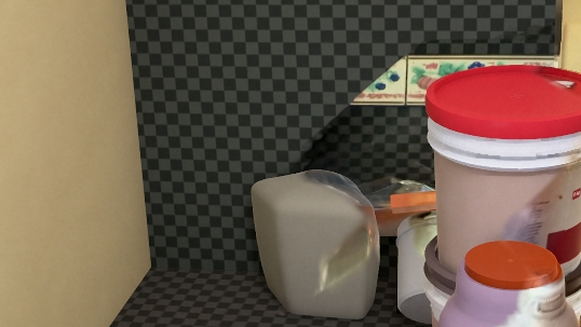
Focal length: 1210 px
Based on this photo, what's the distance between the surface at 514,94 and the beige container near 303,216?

about 0.41 m

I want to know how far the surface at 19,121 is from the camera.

about 1.43 m

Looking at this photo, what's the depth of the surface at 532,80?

about 1.43 m

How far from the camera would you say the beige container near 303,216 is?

about 1.69 m

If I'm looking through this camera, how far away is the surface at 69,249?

about 1.59 m

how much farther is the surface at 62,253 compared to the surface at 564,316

about 0.30 m

